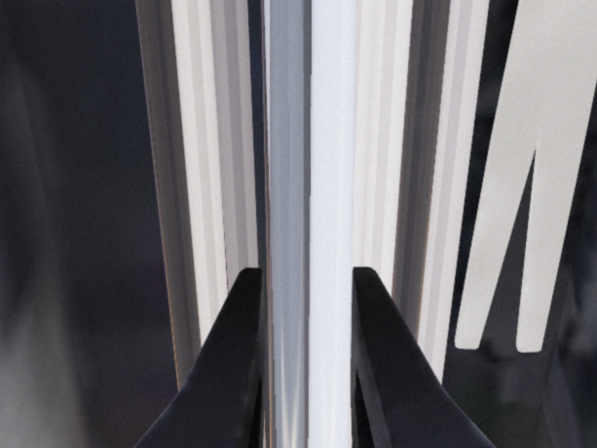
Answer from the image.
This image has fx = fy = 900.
Q: How far do you reckon the straw at (x=324, y=115) is from point (x=563, y=189)?
A: 2.4 inches.
Q: At what distance from the camera does the straw at (x=324, y=115) appear?
A: 4.8 inches.
Q: Distance of point (x=6, y=89) from the lens?
A: 5.8 inches.
Q: Determine the distance from point (x=6, y=89) to point (x=354, y=362).
A: 2.9 inches.
Q: Camera distance of point (x=577, y=148)?
A: 6.2 inches.
Q: I need to know: is point (x=479, y=388) nearer the camera than point (x=97, y=147) is?
A: Nope.
Q: If I'm looking through this camera, how far away is point (x=354, y=362)?
A: 5.2 inches.
Q: distance point (x=97, y=147) and point (x=119, y=161)
A: 0.2 inches.
